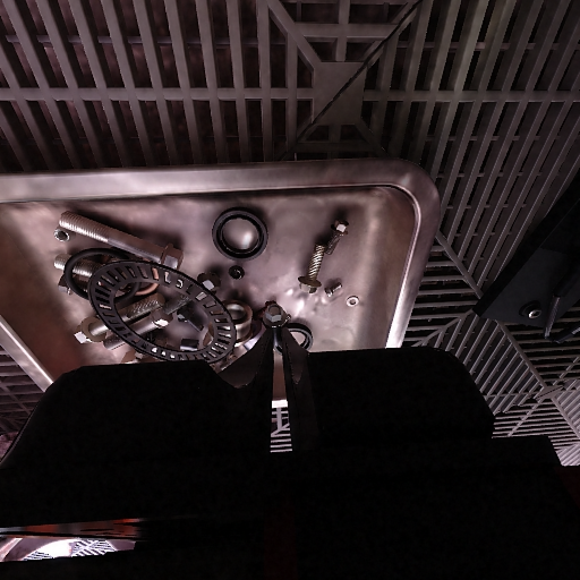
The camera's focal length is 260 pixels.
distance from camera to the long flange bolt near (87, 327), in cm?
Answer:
I'd estimate 18.4 cm.
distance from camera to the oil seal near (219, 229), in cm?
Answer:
I'd estimate 16.2 cm.
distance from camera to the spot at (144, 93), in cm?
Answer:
I'd estimate 12.7 cm.
